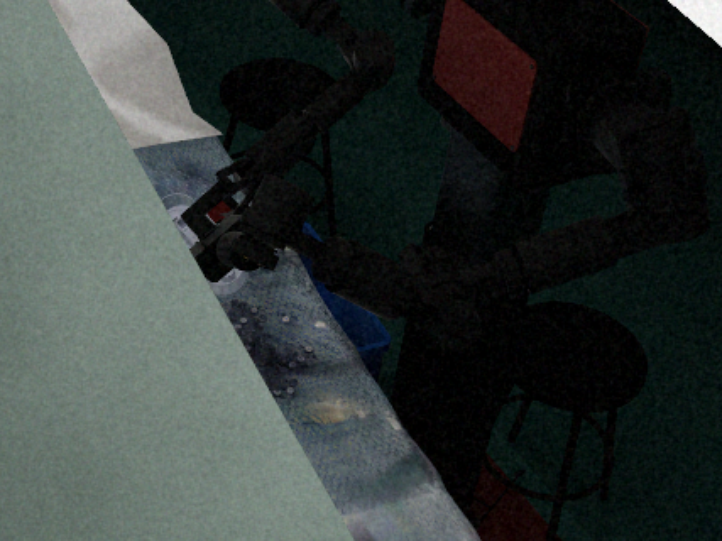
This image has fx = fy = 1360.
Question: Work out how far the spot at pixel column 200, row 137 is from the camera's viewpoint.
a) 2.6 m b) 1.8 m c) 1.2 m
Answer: a) 2.6 m

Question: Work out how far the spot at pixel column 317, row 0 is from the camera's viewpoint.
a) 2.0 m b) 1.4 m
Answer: a) 2.0 m

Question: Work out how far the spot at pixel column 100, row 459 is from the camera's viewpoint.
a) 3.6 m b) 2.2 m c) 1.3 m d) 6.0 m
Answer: c) 1.3 m

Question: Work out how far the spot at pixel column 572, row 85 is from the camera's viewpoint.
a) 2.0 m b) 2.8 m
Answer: a) 2.0 m

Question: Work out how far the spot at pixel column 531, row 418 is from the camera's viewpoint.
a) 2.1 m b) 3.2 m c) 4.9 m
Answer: b) 3.2 m

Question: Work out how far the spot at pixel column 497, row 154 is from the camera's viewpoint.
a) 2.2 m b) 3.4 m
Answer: a) 2.2 m

